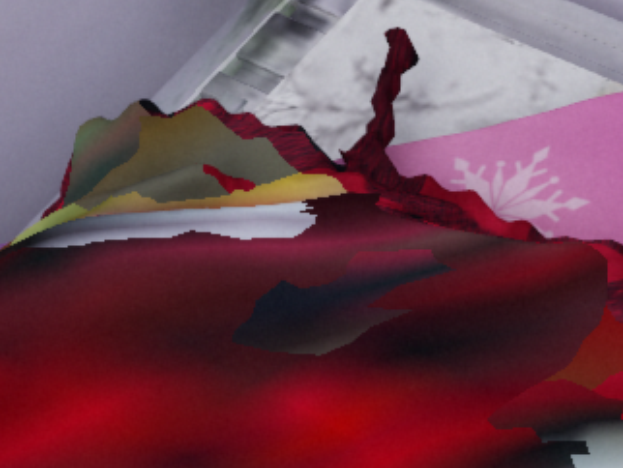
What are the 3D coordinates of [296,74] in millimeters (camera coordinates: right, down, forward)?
(-5, -51, 748)

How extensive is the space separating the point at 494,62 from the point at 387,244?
0.169 metres

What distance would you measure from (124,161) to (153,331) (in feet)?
0.378

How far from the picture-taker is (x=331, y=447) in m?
0.517

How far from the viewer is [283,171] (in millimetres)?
640

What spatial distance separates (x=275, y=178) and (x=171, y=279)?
92 mm

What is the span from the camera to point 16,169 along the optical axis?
0.769 metres

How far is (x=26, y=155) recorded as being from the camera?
77.0 centimetres

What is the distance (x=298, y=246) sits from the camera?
57.5cm

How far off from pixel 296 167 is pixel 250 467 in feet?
0.476

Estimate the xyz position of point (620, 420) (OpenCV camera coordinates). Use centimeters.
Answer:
(6.7, 4.0, 50.7)

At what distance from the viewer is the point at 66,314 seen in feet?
1.791

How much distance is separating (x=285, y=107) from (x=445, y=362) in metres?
0.224

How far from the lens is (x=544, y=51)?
74.7 centimetres

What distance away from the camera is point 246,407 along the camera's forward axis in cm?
52.7

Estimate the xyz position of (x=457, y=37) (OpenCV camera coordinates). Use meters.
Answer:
(0.046, -0.062, 0.743)

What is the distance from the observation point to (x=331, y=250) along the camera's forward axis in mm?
575
